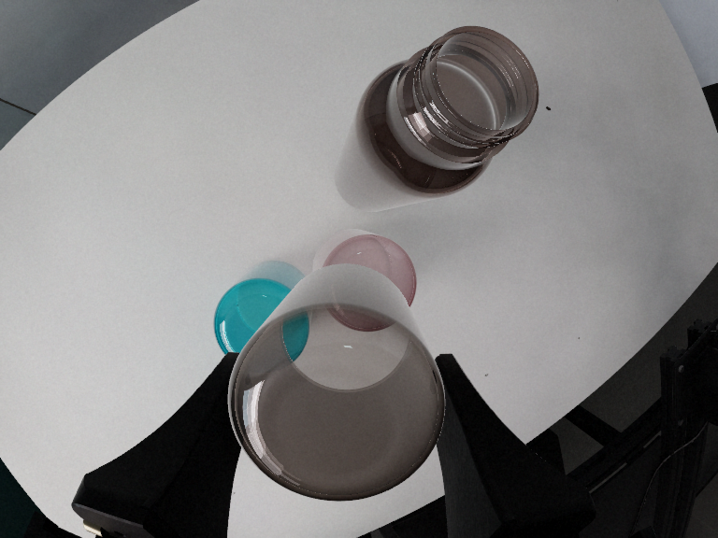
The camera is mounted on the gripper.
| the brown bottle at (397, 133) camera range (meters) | 0.128 |
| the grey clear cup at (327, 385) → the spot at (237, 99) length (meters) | 0.292 |
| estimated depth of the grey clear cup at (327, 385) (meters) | 0.087 |
